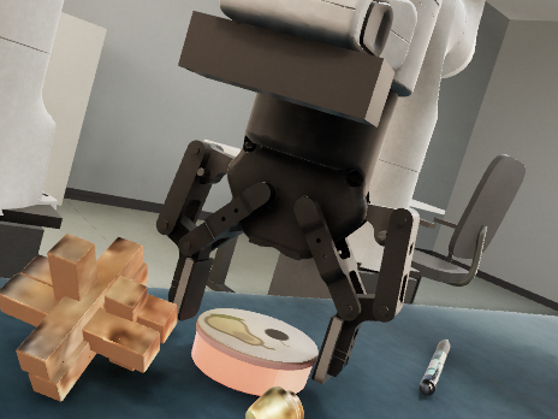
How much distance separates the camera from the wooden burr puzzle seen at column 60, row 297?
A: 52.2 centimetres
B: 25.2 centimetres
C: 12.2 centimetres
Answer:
B
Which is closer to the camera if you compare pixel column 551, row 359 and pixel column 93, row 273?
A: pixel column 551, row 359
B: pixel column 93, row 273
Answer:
B
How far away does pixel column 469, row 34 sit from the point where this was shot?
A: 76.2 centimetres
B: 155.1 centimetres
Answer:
A
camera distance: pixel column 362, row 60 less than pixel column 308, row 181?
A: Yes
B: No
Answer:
A
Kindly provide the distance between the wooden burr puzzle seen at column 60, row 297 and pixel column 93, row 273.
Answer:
1.8 centimetres
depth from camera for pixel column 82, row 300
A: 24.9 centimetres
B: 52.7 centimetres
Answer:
A
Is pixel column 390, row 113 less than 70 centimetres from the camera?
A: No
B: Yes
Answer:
B
